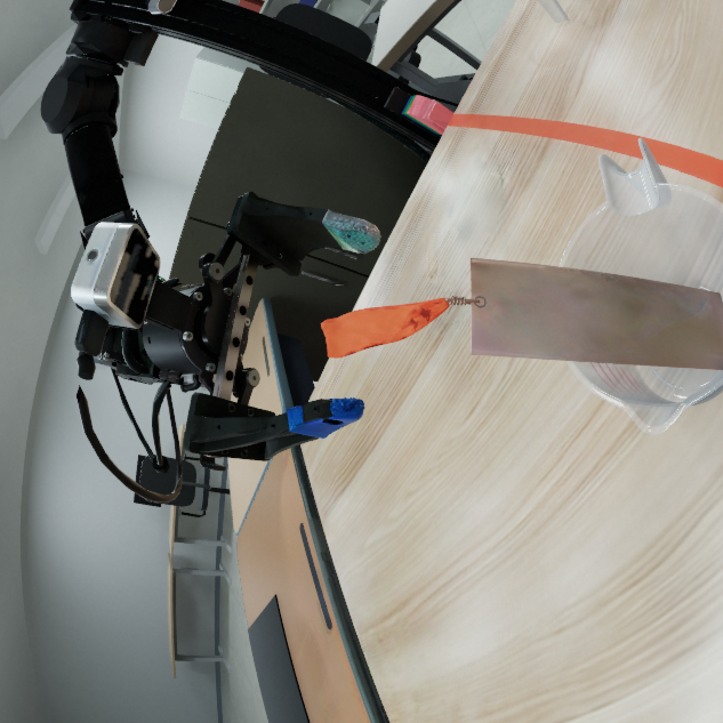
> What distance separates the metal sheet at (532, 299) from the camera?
around 14.4 cm
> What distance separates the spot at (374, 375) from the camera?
around 44.1 cm
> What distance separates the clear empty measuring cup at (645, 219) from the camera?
around 12.6 cm
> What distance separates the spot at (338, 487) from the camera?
around 45.7 cm
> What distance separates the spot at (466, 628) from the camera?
around 23.4 cm
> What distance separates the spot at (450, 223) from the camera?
around 36.9 cm
